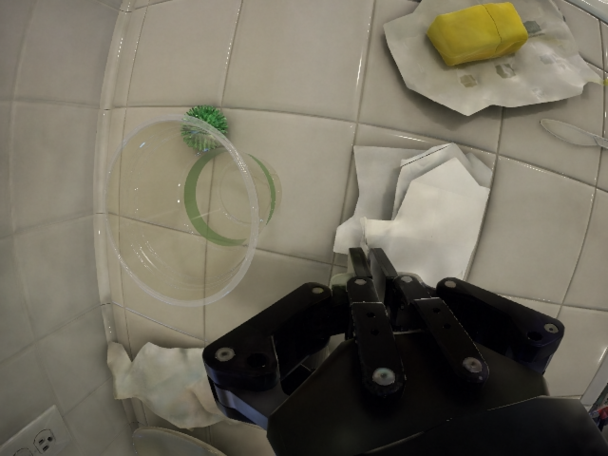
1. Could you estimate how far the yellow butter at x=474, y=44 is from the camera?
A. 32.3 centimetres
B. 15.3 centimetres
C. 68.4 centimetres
B
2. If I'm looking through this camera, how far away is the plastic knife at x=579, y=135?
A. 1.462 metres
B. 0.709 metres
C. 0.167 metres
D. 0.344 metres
C
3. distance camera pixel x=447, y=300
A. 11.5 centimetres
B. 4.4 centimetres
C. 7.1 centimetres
A
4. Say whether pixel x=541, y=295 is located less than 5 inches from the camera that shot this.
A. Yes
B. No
B
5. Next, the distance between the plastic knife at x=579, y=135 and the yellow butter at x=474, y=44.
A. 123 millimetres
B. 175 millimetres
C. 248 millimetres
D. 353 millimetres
A
